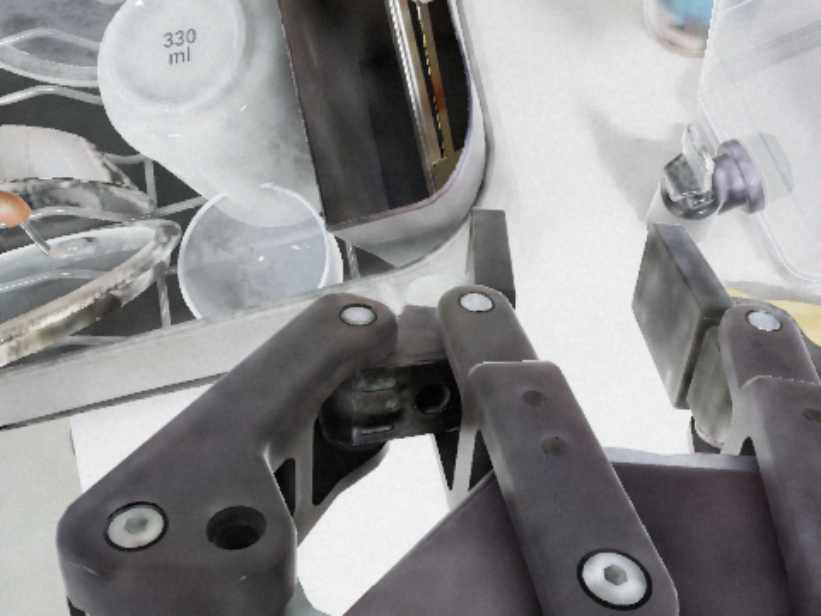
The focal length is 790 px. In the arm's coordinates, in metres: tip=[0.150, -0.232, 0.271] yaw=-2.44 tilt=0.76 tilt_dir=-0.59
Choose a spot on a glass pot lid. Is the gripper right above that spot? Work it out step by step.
Glass pot lid: pixel (33, 318)
Where the gripper would land: (590, 374)
Gap right in the image ~ -0.181 m
Gap up in the image ~ -0.007 m, after correcting for the viewing angle (in raw pixels, the point is above the landing spot)
Image right, in the arm's axes = (cos(yaw), sin(yaw)) = (cos(-2.44), sin(-2.44)) = (-0.764, -0.645)
Image up, in the arm's axes = (-sin(yaw), cos(yaw)) = (0.645, -0.764)
Move = gap right * image right + gap up * image up = -0.181 * (-0.764, -0.645) + (-0.007) * (0.645, -0.764) = (0.134, 0.122) m
New position = tip + move = (0.150, -0.232) + (0.134, 0.122) = (0.284, -0.110) m
Distance to move = sqrt(0.134**2 + 0.122**2) = 0.181 m
Lined up (within 0.02 m)? 0.181 >= 0.02, so no
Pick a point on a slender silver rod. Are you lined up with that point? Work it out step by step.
Slender silver rod: pixel (430, 156)
Where the gripper would land: (590, 374)
Gap right in the image ~ -0.059 m
Gap up in the image ~ 0.068 m
Image right, in the arm's axes = (cos(yaw), sin(yaw)) = (cos(-2.44), sin(-2.44)) = (-0.764, -0.645)
Image up, in the arm's axes = (-sin(yaw), cos(yaw)) = (0.645, -0.764)
Move = gap right * image right + gap up * image up = -0.059 * (-0.764, -0.645) + 0.068 * (0.645, -0.764) = (0.089, -0.014) m
New position = tip + move = (0.150, -0.232) + (0.089, -0.014) = (0.239, -0.246) m
Distance to move = sqrt(0.089**2 + (-0.014)**2) = 0.090 m
Lined up (within 0.02 m)? 0.090 >= 0.02, so no
